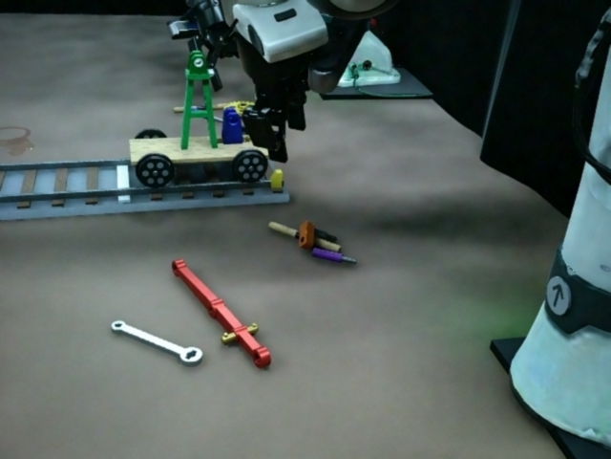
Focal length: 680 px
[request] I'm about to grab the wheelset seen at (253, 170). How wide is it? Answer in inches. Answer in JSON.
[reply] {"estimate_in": 2.1}
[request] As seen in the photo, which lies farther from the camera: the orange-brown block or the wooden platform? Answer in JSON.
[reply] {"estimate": "wooden platform"}
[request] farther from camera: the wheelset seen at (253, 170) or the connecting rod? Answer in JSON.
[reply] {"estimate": "wheelset"}
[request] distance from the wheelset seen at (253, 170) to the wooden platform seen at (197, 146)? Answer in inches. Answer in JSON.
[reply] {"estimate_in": 3.8}
